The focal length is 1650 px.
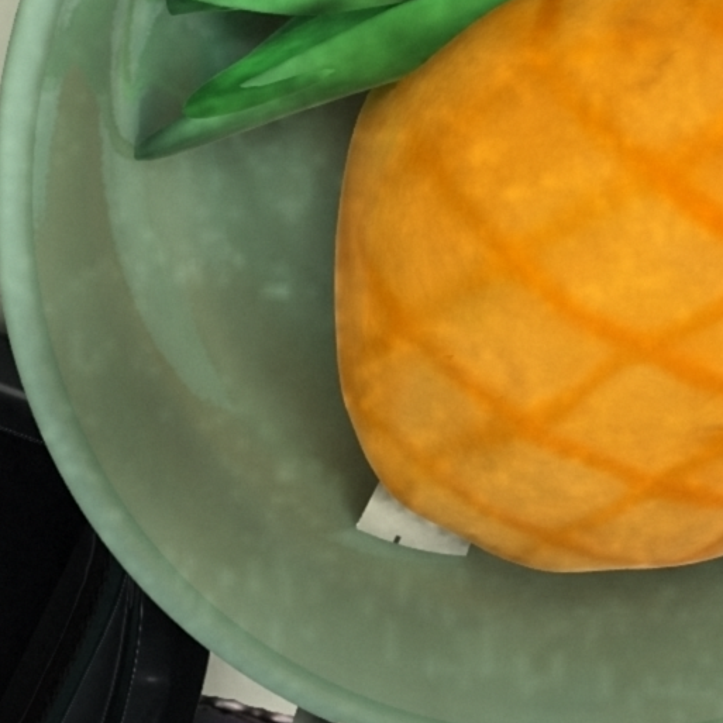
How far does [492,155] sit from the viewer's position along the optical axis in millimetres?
207

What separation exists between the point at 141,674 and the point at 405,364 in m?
0.092

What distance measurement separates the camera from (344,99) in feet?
0.885

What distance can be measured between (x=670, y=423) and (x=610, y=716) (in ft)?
0.170

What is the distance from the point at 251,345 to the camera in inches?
10.11

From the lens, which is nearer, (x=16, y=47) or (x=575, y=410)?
(x=16, y=47)

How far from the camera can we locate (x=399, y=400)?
0.227 m

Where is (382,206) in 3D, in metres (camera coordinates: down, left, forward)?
(-0.021, -0.003, 0.220)

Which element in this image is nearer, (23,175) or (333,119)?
(23,175)

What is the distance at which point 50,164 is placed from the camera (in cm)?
19.7

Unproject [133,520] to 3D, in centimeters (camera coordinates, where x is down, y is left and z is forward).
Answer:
(2.0, 2.9, 21.2)

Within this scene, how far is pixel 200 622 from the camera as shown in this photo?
8.52 inches

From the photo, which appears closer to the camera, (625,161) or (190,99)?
(625,161)

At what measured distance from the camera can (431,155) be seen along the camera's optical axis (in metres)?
0.212

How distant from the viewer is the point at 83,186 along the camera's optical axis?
208mm

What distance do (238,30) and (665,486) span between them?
0.096 meters

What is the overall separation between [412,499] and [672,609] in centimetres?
4.7

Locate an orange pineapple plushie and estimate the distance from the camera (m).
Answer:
[551,172], 0.202 m
